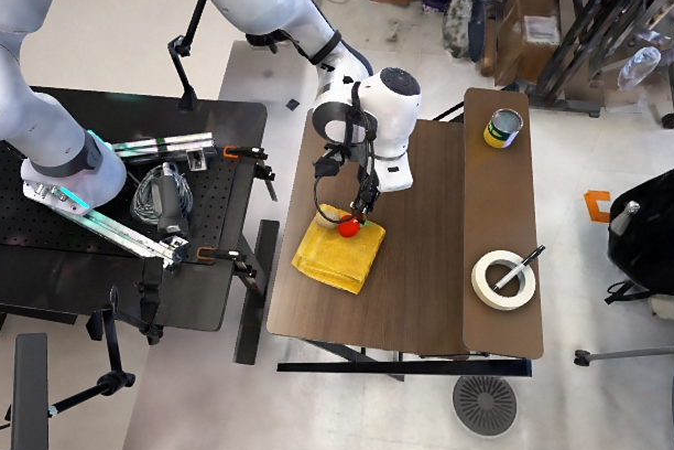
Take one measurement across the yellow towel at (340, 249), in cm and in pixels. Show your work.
Physical span ≈ 17.1 cm
Edges: (305, 234), (371, 263)
Span in pixels = √((371 - 305)² + (263 - 234)²) = 72 px
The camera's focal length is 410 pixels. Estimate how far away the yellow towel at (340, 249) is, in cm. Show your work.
Distance from the camera = focal length × physical span / span in pixels = 410 × 17.1 / 72 = 97.4 cm
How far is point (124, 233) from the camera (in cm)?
87.7
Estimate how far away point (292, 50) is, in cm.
216.2
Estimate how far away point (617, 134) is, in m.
1.929
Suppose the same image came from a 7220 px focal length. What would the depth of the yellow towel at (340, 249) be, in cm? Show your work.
Distance from the camera = focal length × physical span / span in pixels = 7220 × 17.1 / 72 = 1714.8 cm
